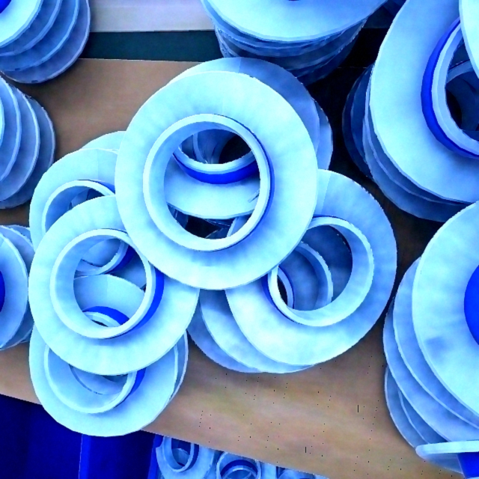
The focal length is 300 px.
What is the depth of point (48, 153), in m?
0.335
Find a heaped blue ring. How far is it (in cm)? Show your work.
Position in the image: (77, 230)
Edges: (47, 232), (160, 357)
Size in pixels = sqrt((160 - 47)^2 + (357 - 232)^2) = 169 px
Actual size: about 13.2 cm
Distance = focal length * actual size / size in pixels = 300 * 13.2 / 169 = 23.4 cm
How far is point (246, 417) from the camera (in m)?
0.303
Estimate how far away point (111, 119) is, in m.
0.329
